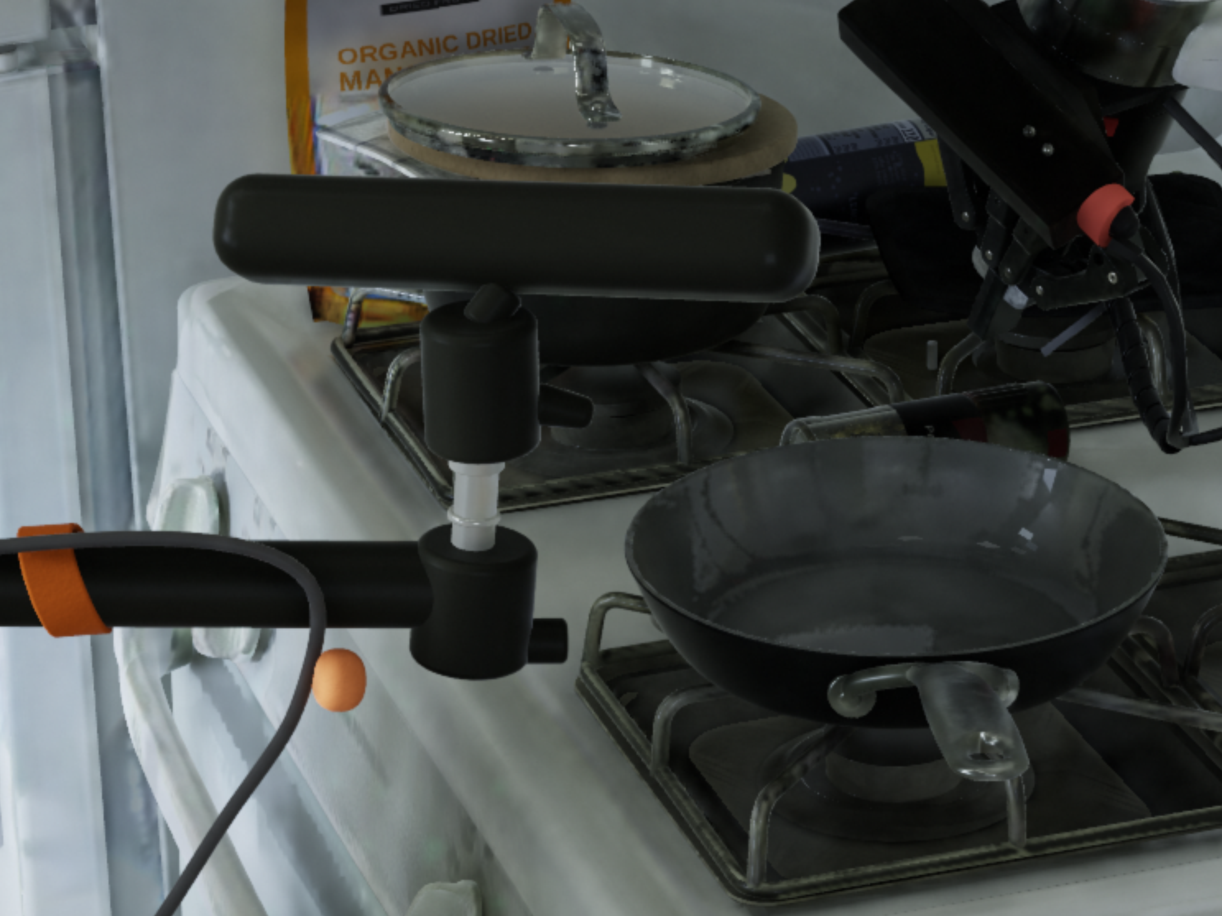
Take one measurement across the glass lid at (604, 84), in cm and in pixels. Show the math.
Physical size ~ 16.3 cm
Edge pixels: (381, 84), (747, 84)
Size in the image = 747 - 381 = 366 px
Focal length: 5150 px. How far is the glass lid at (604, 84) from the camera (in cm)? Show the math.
Distance from the camera = focal length * physical size / size in the image = 5150 * 16.3 / 366 = 229.4 cm
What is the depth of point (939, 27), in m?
2.028
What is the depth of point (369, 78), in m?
2.364
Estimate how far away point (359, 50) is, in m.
2.356
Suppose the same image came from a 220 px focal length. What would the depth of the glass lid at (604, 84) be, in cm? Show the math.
Distance from the camera = focal length * physical size / size in the image = 220 * 16.3 / 366 = 9.8 cm
